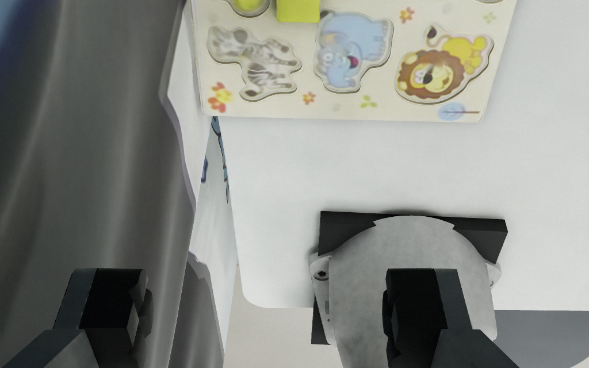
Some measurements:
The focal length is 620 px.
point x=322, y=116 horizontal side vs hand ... right
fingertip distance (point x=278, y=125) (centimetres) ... 37
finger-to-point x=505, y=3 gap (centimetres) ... 35
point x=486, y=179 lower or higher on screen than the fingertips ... higher
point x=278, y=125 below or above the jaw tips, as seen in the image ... above
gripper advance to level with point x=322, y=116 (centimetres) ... 31
